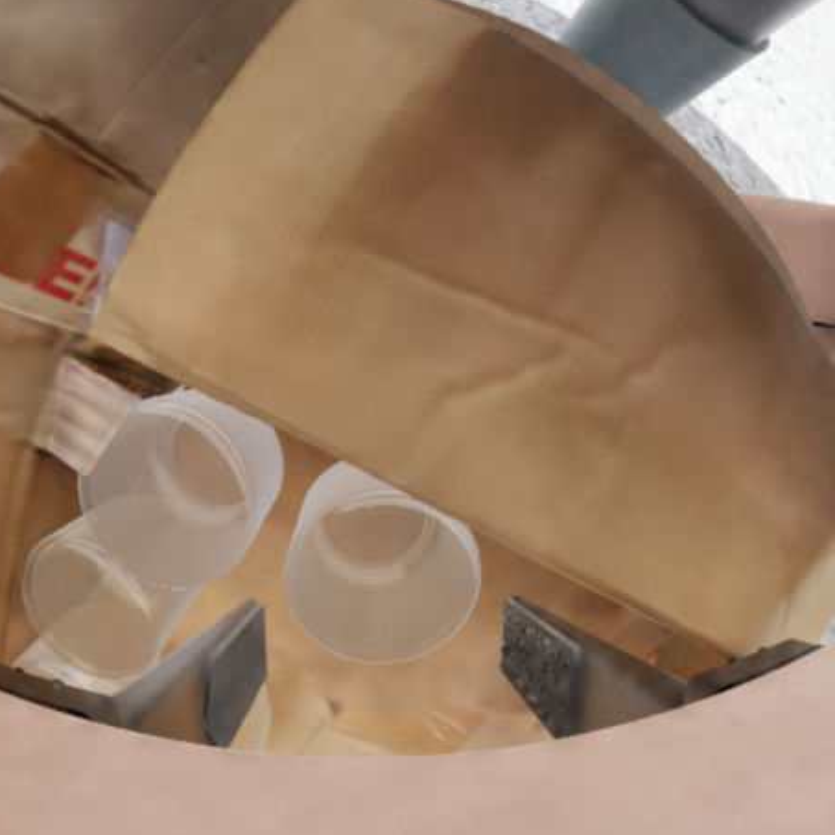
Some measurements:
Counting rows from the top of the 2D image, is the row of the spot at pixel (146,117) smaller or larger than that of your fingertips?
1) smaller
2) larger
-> 1) smaller
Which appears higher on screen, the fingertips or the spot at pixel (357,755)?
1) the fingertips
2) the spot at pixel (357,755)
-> 1) the fingertips
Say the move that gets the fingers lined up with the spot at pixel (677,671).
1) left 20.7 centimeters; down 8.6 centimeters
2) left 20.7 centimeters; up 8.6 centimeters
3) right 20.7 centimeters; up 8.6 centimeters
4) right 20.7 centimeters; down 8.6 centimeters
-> 4) right 20.7 centimeters; down 8.6 centimeters
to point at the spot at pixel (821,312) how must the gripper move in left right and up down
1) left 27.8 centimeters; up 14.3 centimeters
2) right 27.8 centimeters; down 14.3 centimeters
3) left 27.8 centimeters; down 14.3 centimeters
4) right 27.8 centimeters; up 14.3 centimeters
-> 4) right 27.8 centimeters; up 14.3 centimeters
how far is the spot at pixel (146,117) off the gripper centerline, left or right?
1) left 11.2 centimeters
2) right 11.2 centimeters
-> 1) left 11.2 centimeters
